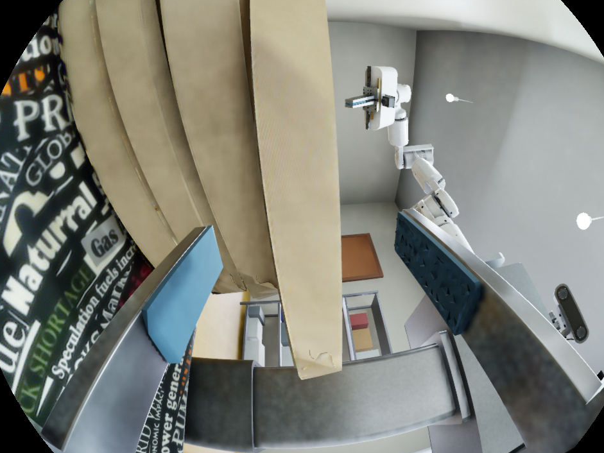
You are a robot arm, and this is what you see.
I'd like the distance from the camera to the brown pizza box at <310, 161>.
A. 4.6 inches B. 3.0 inches
A.
Could you work out the distance between the spot at pixel <205, 72> and the brown pizza box at <310, 161>?
A. 3.0 inches B. 5.2 inches
A.
depth of the spot at pixel <339, 222>
A. 9.9 inches B. 5.3 inches
B.
